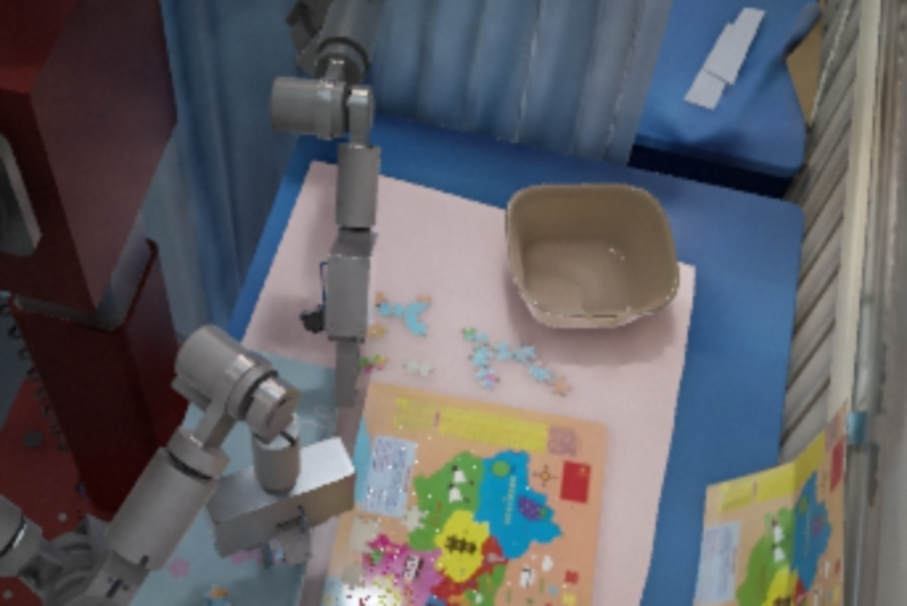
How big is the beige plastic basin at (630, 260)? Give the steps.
Physical size ≈ 21.6 cm
Edge pixels: (507, 259), (676, 252)
Size in pixels = √((676 - 507)² + (259 - 252)²) = 169 px
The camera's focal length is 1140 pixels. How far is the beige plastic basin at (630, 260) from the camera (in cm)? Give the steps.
Distance from the camera = focal length × physical size / size in pixels = 1140 × 21.6 / 169 = 145.7 cm
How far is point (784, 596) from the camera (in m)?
1.212
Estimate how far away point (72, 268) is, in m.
1.055
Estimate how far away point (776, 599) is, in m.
1.220
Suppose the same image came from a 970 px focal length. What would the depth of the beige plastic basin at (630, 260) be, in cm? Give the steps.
Distance from the camera = focal length × physical size / size in pixels = 970 × 21.6 / 169 = 124.0 cm
